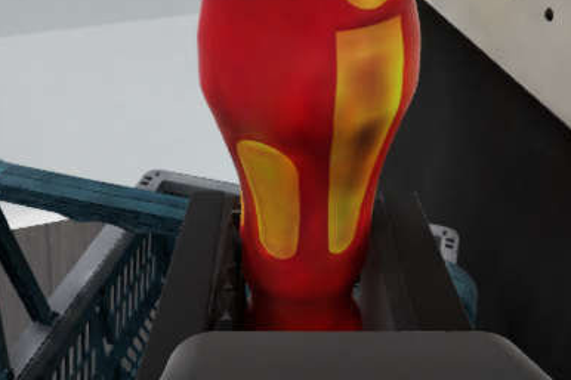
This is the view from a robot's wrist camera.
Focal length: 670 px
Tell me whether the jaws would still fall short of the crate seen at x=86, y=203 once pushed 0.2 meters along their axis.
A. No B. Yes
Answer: A
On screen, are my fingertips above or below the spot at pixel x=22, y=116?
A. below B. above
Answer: A
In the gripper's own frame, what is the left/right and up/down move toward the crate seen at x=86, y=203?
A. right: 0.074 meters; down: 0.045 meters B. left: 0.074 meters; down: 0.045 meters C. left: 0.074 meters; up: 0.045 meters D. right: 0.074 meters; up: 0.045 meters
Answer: B
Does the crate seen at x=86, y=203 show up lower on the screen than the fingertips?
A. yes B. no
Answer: B
